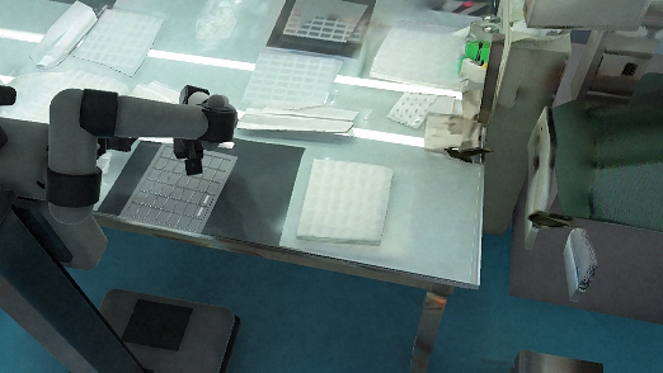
the pale folded packet located at x=73, y=33 ↔ the grid tray located at x=161, y=206 distance: 0.8 metres.
width of the pale grid sheet located at x=300, y=88 in scene: 0.3 metres.
shallower of the grid tray located at x=161, y=206 and the pale grid sheet located at x=300, y=88: The grid tray.
measured depth of the pale folded packet located at x=73, y=33: 2.1 metres.
